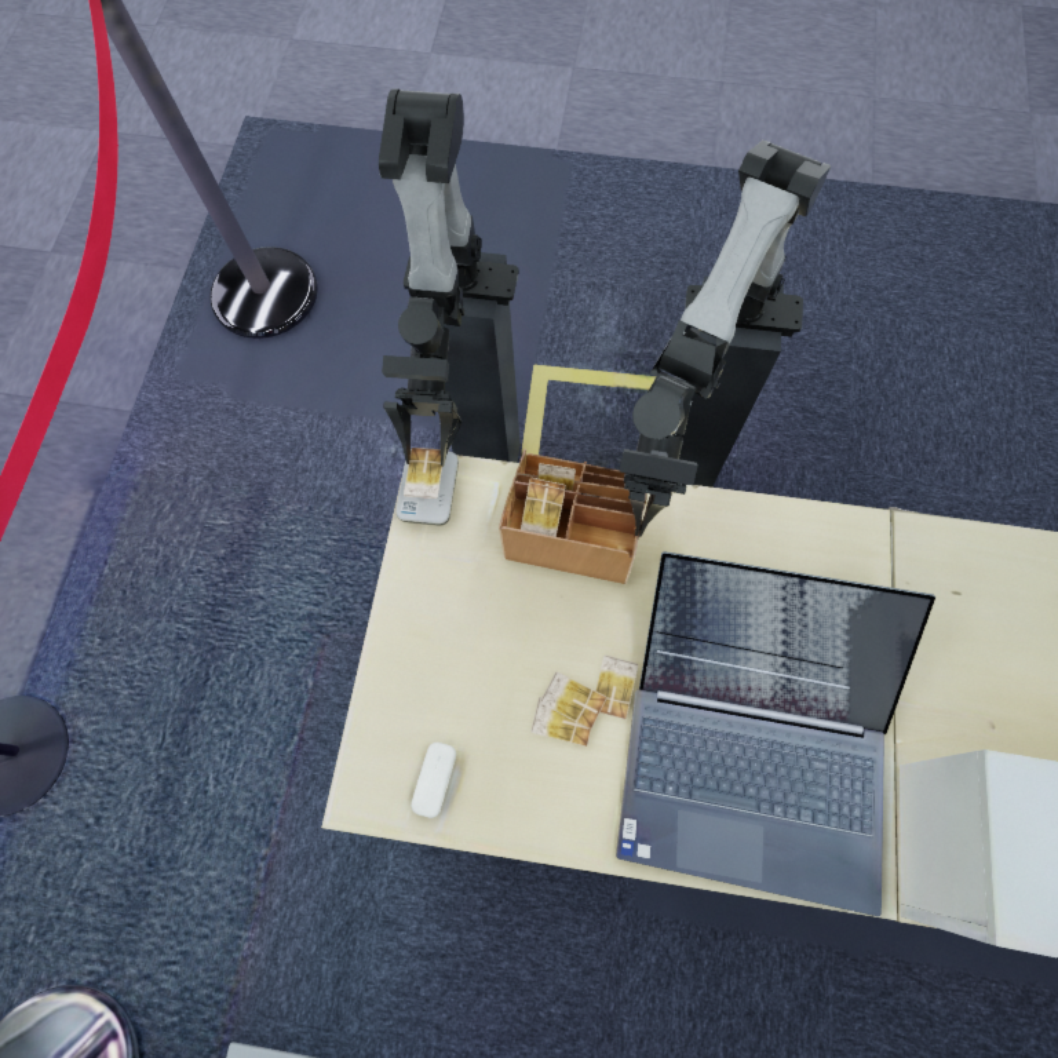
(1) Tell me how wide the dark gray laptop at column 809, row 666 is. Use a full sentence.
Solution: The real width of the dark gray laptop at column 809, row 666 is about 36.1 cm.
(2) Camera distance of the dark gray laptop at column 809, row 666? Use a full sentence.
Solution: By my estimate, the dark gray laptop at column 809, row 666 is 108.5 cm from the camera.
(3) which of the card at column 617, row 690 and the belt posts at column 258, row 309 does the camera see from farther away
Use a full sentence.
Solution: Of the card at column 617, row 690 and the belt posts at column 258, row 309, the one farther from the camera is the belt posts.
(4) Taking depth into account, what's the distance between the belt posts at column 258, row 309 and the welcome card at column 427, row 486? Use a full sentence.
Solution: As the crow flies, the belt posts at column 258, row 309 to the welcome card at column 427, row 486 is 136.7 cm.
